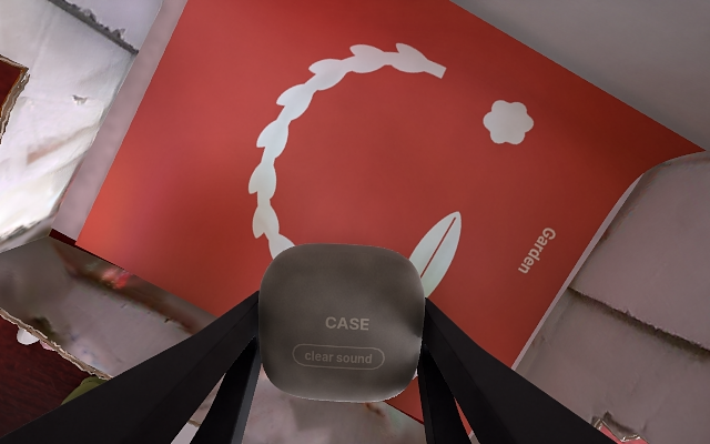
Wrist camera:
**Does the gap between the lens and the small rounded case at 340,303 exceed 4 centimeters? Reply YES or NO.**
YES

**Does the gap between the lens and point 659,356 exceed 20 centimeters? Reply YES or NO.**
NO

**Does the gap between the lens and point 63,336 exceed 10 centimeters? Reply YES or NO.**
YES

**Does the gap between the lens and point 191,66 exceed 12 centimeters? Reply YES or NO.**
YES

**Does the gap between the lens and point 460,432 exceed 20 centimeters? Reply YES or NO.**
NO

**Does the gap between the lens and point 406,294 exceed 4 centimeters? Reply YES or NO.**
YES

